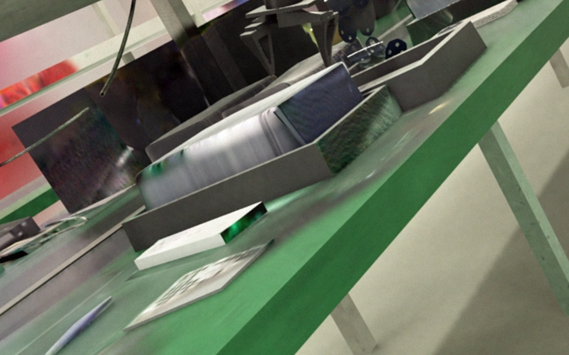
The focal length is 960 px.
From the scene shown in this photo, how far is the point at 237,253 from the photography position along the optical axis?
3.265 feet

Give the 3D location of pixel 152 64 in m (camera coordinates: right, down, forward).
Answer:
(-0.323, -0.275, 2.349)

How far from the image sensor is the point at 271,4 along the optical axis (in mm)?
1399

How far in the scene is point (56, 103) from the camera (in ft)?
7.405

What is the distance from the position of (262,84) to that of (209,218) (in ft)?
2.355

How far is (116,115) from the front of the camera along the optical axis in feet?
7.276

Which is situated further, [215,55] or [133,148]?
[215,55]

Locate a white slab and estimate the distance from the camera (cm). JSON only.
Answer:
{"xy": [223, 232], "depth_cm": 108.8}

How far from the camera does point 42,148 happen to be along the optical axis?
237.6cm

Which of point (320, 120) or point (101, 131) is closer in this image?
point (320, 120)

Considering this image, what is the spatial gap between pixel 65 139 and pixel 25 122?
0.408 feet

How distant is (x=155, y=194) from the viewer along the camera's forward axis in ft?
4.320

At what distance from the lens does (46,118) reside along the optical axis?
230.6 centimetres

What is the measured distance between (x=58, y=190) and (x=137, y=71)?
0.378 m

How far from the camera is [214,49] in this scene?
2496 millimetres

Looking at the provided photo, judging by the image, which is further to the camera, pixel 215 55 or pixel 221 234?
pixel 215 55

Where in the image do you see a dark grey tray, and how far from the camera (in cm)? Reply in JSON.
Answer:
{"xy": [191, 213], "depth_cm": 126.9}

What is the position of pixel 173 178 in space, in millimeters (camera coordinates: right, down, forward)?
(-148, 1, 1283)

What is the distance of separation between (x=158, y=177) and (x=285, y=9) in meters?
0.310
